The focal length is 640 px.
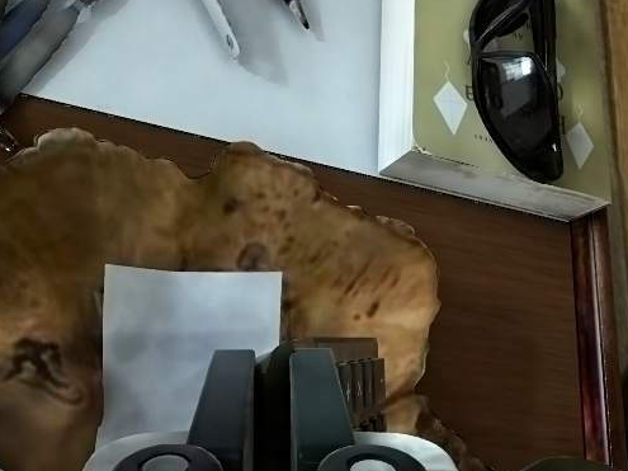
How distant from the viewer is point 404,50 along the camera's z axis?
36.4 cm

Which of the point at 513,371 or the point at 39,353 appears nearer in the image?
the point at 39,353

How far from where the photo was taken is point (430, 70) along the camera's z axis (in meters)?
0.355

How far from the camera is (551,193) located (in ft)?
1.242

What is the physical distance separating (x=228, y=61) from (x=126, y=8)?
2.30 inches

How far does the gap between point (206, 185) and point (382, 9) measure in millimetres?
196

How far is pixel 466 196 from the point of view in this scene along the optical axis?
387mm

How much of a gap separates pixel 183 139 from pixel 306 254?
92 millimetres

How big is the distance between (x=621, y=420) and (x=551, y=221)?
0.404 ft

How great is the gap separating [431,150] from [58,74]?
19.0 cm

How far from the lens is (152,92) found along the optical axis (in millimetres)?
324

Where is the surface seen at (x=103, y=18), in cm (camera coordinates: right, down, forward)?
(-10.7, -11.0, 32.5)

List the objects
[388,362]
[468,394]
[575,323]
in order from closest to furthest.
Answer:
[388,362] < [468,394] < [575,323]

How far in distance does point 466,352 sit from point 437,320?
0.95 inches

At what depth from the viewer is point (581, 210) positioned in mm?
399

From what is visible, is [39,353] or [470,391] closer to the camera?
[39,353]

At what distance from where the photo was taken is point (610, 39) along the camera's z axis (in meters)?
1.165

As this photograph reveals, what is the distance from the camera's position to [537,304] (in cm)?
38.5

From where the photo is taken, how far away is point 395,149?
1.153 ft

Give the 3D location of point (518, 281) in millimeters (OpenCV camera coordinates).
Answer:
(120, 27, 384)

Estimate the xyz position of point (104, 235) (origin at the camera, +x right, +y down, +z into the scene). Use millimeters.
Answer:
(-88, 0, 264)

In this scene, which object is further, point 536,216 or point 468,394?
point 536,216

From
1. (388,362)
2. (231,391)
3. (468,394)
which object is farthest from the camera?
(468,394)
